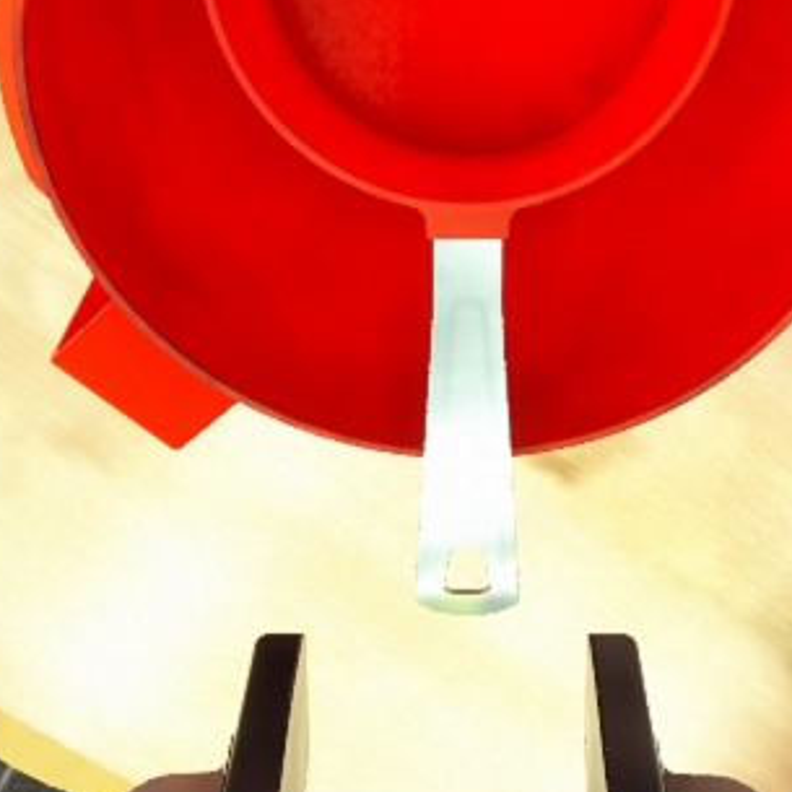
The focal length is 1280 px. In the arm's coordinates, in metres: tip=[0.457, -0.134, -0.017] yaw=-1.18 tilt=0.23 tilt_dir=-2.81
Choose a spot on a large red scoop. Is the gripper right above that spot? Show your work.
Large red scoop: pixel (507, 19)
Where the gripper would land: (453, 442)
Error right in the picture: about 0.010 m
Error up in the picture: about 0.056 m
Picture right, in the arm's axes = (cos(yaw), sin(yaw)) = (cos(-1.18), sin(-1.18)) = (0.381, -0.925)
Picture up, in the arm's axes = (-sin(yaw), cos(yaw)) = (0.925, 0.381)
Move = error right * picture right + error up * picture up = 0.010 * (0.381, -0.925) + 0.056 * (0.925, 0.381) = (0.056, 0.012) m
New position = tip + move = (0.457, -0.134) + (0.056, 0.012) = (0.513, -0.122) m
Distance to move = sqrt(0.056^2 + 0.012^2) = 0.057 m
Lined up (within 0.02 m)? 0.057 >= 0.02, so no
